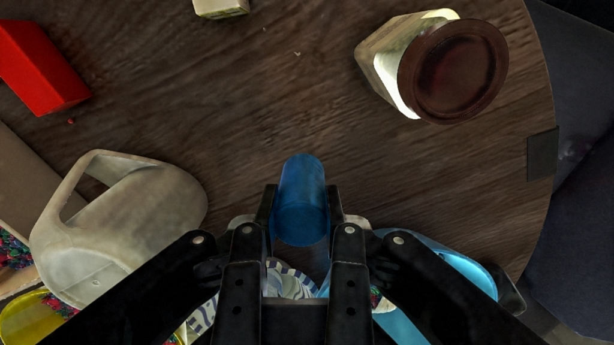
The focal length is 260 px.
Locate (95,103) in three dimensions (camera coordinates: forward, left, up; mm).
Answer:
(218, 177, 58)

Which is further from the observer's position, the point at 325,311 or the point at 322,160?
the point at 322,160

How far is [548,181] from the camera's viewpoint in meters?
0.26

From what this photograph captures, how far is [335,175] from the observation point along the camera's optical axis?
0.25 m

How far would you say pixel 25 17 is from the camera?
0.19 meters

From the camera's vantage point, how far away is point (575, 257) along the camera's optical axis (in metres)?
0.93

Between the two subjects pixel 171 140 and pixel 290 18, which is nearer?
pixel 290 18

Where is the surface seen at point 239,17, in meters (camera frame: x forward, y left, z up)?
(0.191, 0.050, 0.115)

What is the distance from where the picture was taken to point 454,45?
105 mm

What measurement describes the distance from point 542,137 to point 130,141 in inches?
14.64

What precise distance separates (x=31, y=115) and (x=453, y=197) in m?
0.39

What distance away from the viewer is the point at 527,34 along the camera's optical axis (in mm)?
199

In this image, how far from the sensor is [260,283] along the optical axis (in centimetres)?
8.0

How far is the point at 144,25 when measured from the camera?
0.19 meters

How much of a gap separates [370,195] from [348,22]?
0.510 ft

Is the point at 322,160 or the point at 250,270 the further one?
the point at 322,160

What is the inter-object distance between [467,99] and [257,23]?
155 millimetres

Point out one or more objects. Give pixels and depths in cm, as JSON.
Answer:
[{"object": "blue block", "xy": [295, 226], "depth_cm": 13.3}, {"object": "red block", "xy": [20, 57], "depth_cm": 17.5}]
